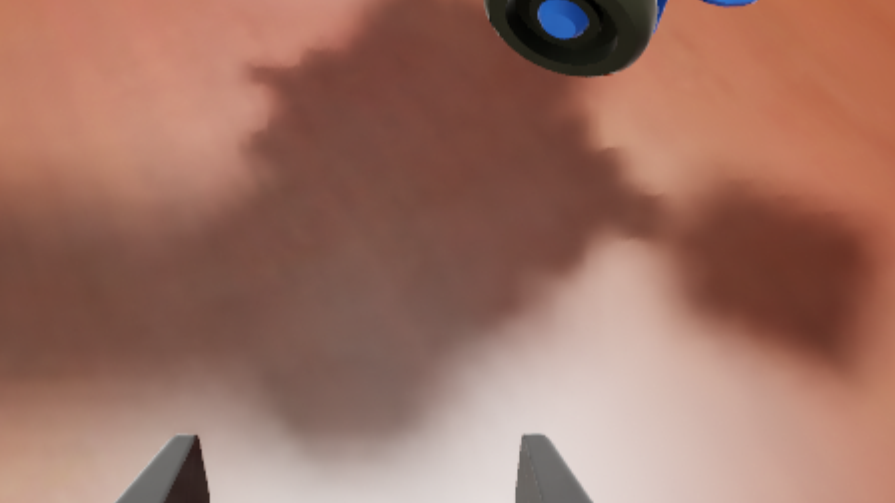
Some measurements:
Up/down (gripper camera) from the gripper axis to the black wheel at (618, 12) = Up
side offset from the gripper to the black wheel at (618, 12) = 4 cm right
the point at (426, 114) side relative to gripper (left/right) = Right
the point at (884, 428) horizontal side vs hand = Right
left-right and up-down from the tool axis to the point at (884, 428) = 12 cm right; 6 cm down
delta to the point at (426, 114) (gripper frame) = 1 cm right; 2 cm down; 14 cm forward
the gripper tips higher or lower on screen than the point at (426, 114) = Lower
